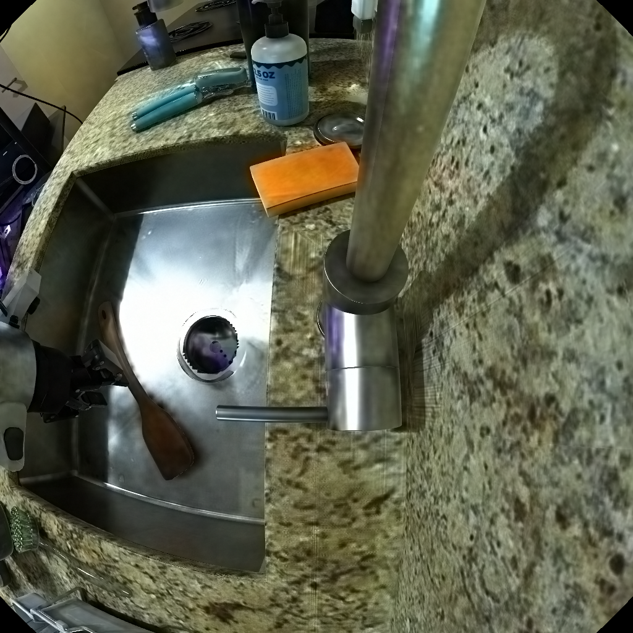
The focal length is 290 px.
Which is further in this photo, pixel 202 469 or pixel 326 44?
pixel 326 44

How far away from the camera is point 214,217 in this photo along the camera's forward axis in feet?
1.564

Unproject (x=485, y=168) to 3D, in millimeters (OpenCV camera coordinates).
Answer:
(79, -69, 107)

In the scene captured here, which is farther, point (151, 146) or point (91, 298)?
point (91, 298)

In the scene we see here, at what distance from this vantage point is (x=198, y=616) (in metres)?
0.170

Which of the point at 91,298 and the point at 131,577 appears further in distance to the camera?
the point at 91,298

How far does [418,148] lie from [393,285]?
0.094 metres

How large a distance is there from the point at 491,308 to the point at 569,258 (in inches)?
2.02

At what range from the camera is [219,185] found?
0.441 m

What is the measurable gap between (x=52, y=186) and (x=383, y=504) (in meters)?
0.680

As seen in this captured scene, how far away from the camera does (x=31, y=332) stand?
0.959 feet

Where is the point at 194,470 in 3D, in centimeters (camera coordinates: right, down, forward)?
(-17.9, 22.5, 36.0)

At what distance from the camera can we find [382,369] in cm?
16.3

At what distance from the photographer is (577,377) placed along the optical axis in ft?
0.197

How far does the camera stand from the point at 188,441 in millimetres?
374

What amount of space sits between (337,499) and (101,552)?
28.4 cm

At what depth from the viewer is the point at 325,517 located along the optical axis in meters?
0.210
